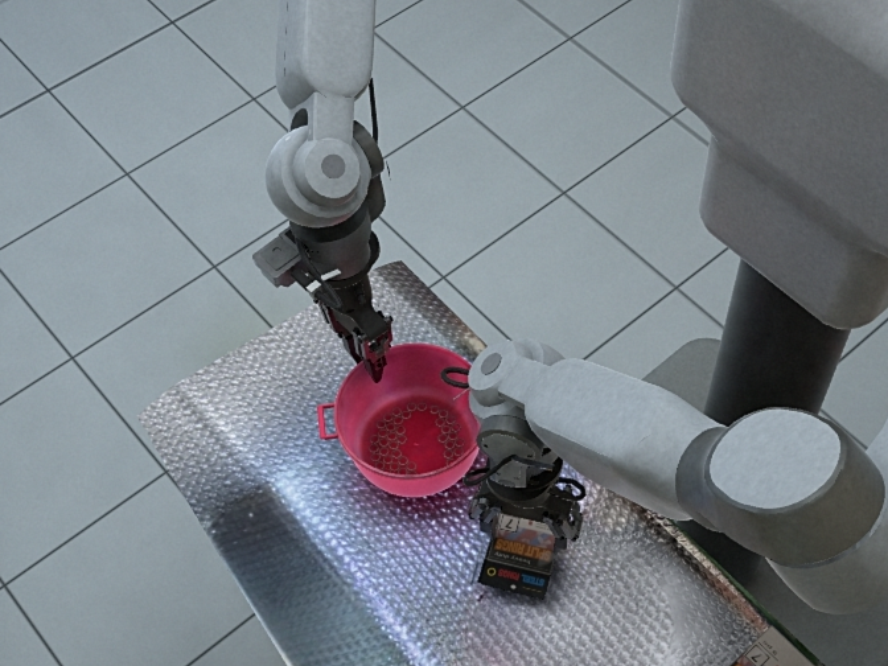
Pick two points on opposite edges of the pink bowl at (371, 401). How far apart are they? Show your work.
Physical size ≈ 16.7 cm
Opposite edges: (361, 471), (467, 360)
Size in pixels = √((467 - 361)² + (471 - 360)²) = 153 px
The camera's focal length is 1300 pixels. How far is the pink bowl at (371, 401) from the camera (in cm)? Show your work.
Depth = focal length × physical size / size in pixels = 1300 × 16.7 / 153 = 141.9 cm
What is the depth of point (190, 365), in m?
2.381
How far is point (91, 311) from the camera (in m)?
2.451
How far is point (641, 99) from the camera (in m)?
2.758
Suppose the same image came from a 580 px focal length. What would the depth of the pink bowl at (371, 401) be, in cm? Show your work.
Depth = focal length × physical size / size in pixels = 580 × 16.7 / 153 = 63.3 cm
